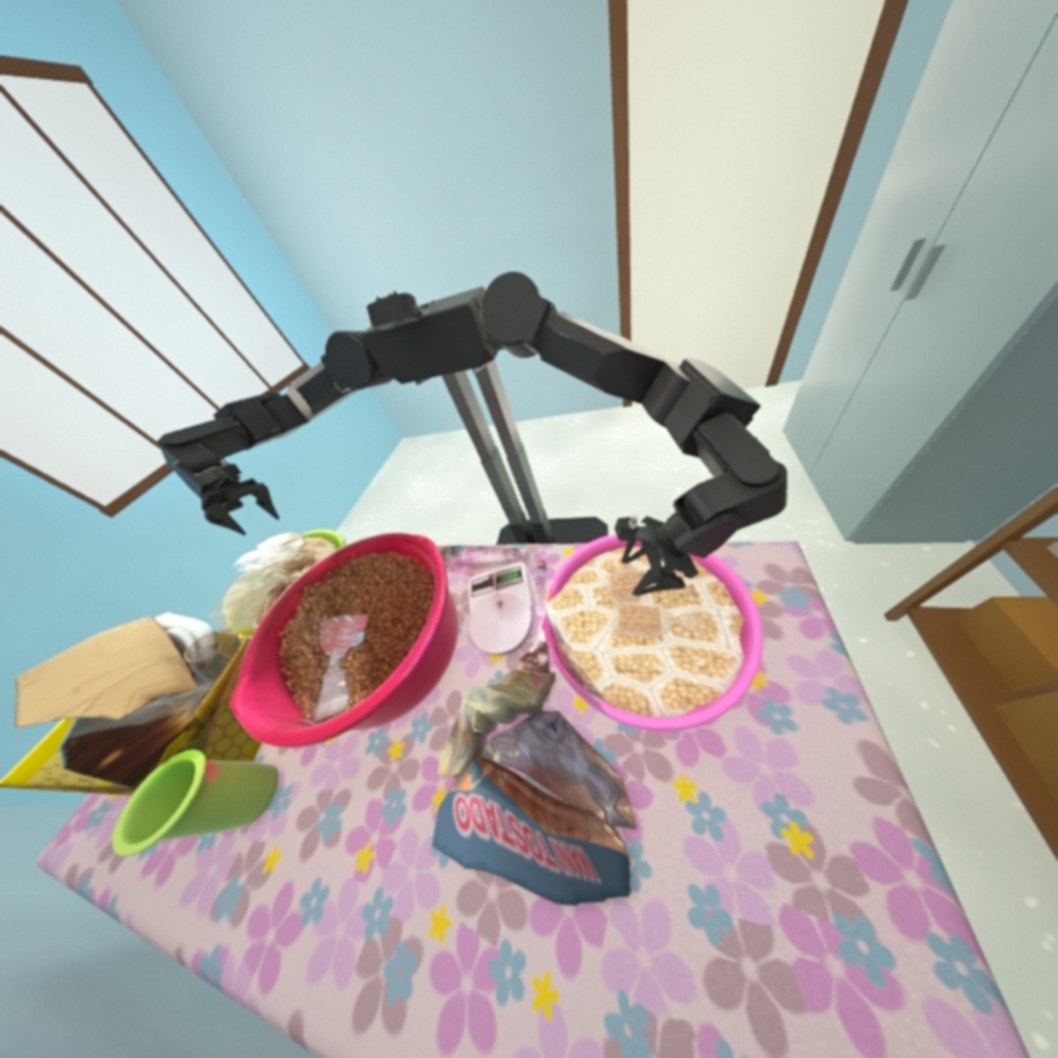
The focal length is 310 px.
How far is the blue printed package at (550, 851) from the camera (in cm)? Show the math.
Actual size ≈ 27.3 cm
Edge pixels: (445, 797), (630, 892)
Size in pixels = √((630 - 445)² + (892 - 797)²) = 208 px
Depth = focal length · actual size / size in pixels = 310 · 27.3 / 208 = 40.7 cm
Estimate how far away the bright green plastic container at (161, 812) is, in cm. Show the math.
Actual size ≈ 13.3 cm
Edge pixels: (181, 753), (201, 834)
Size in pixels = √((201 - 181)² + (834 - 753)²) = 83 px
Depth = focal length · actual size / size in pixels = 310 · 13.3 / 83 = 49.7 cm
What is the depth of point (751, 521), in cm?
40.8
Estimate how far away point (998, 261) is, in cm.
81.9
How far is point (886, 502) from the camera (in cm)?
123.1
